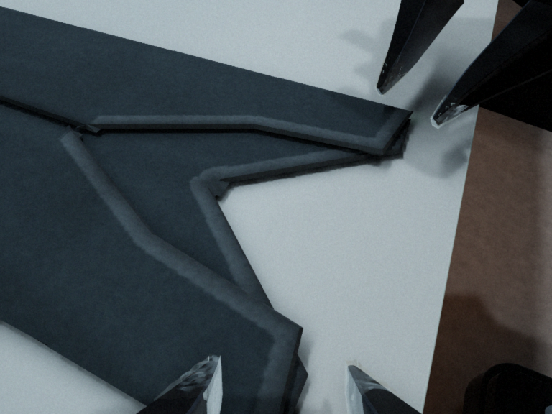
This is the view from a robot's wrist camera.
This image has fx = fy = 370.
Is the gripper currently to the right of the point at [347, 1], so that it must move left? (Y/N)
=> N
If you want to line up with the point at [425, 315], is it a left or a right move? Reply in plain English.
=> Right, that's it.
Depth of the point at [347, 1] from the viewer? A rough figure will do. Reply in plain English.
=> Around 30 cm.
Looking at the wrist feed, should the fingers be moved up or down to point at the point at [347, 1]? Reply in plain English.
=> Looks like up.
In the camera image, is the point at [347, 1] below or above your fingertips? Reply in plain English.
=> The point at [347, 1] appears above the fingertips in the camera image.
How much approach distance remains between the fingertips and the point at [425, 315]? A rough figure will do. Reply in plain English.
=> I'd say 4 cm.
